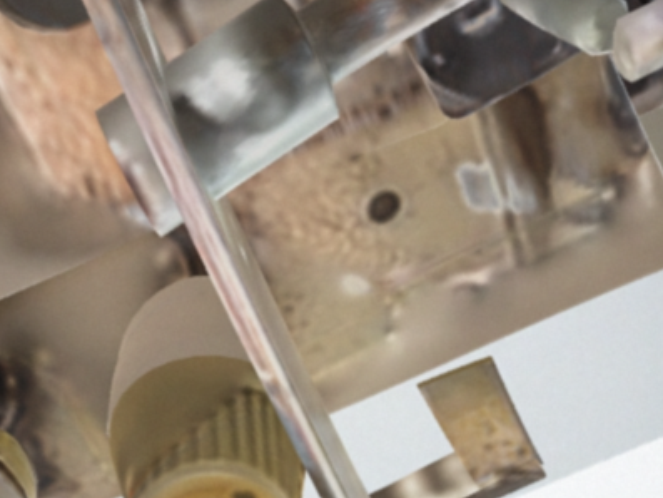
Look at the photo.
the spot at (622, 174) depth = 17.6 centimetres.
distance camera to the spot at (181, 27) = 15.1 centimetres.
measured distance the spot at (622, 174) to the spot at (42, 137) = 7.1 centimetres.
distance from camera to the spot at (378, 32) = 12.0 centimetres.
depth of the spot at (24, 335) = 16.5 centimetres.
